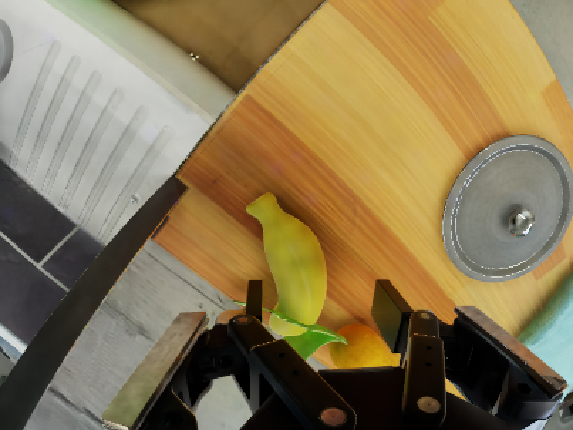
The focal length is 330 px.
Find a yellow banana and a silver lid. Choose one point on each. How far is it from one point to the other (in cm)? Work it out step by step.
Yellow banana: pixel (289, 271), depth: about 16.9 cm
Silver lid: pixel (511, 207), depth: about 15.5 cm
Offset in the image plane: about 13.5 cm
Depth offset = 16.9 - 15.5 = 1.4 cm
Total distance = sqrt(offset in the image plane^2 + depth offset^2) = sqrt(13.5^2 + 1.4^2) = 13.6 cm
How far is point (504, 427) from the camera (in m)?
0.07
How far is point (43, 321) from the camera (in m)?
0.15
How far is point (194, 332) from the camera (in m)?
0.11
